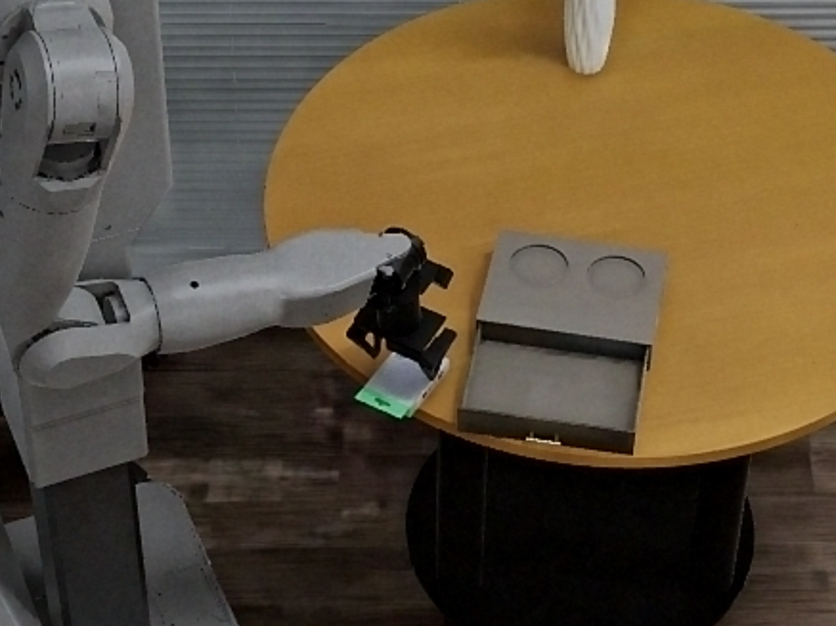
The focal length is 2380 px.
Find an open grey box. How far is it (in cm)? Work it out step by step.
Pixel: (553, 291)
Endpoints: (476, 327), (652, 357)
Size in pixels = √((652 - 476)² + (357 - 327)²) = 179 px
Physical size ≈ 24.1 cm
Distance = focal length × physical size / size in pixels = 2380 × 24.1 / 179 = 320.4 cm
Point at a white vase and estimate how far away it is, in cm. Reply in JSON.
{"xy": [582, 41], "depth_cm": 362.1}
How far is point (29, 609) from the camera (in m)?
3.32
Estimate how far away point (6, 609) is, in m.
3.22
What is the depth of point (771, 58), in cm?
373.0
